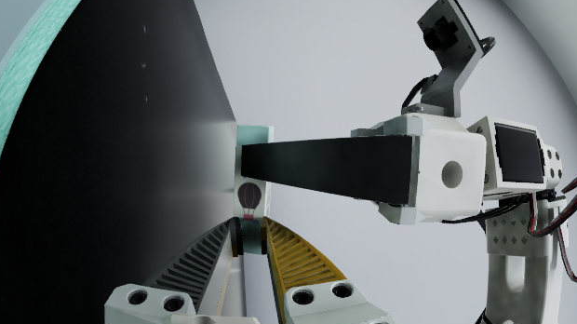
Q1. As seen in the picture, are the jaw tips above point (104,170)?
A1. no

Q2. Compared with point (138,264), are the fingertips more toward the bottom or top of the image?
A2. top

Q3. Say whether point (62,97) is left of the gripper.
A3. yes

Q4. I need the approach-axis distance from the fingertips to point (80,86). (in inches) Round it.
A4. 1 inch

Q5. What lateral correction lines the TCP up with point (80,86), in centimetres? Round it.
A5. 11 centimetres to the left

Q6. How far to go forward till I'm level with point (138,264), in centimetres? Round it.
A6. 3 centimetres

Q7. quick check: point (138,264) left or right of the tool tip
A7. left

